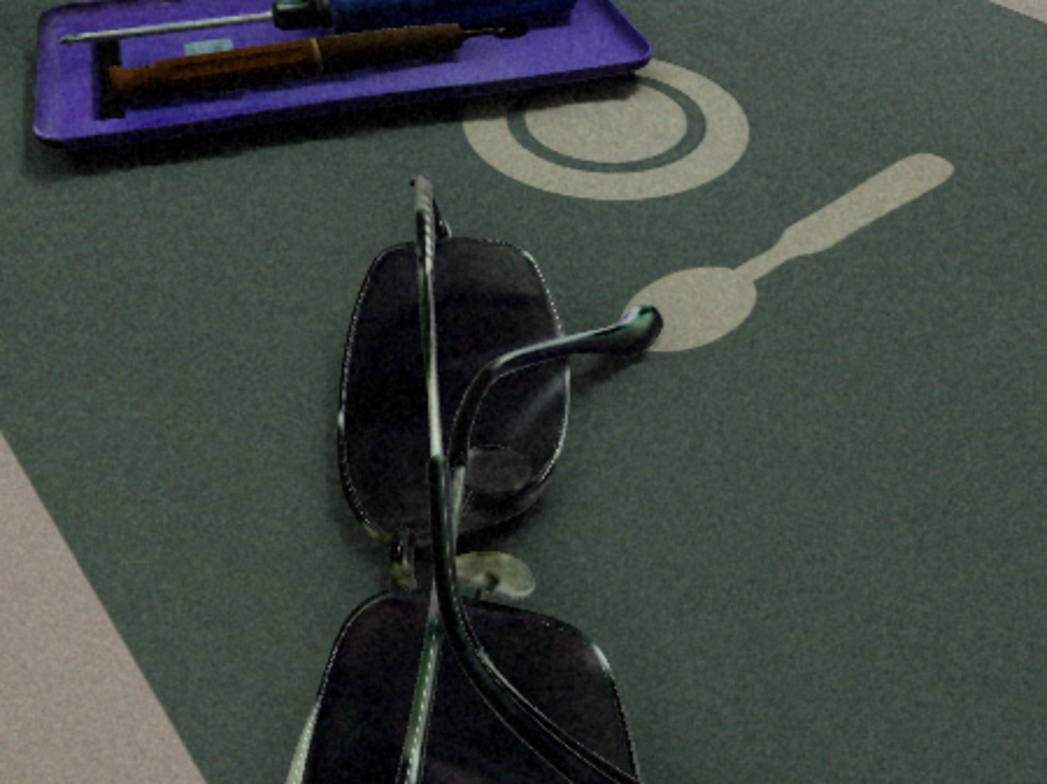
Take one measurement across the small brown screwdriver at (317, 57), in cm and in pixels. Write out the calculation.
Real span ≈ 9.7 cm
Endpoints: (111, 87), (502, 31)
Span in pixels = √((502 - 111)² + (87 - 31)²) = 395 px
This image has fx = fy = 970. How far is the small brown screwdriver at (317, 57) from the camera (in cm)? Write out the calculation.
Depth = focal length · real span / span in pixels = 970 · 9.7 / 395 = 23.8 cm
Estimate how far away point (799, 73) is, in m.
0.260
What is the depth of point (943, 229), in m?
0.210
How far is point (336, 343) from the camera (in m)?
0.178
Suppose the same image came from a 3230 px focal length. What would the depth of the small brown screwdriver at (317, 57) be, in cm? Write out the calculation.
Depth = focal length · real span / span in pixels = 3230 · 9.7 / 395 = 79.3 cm
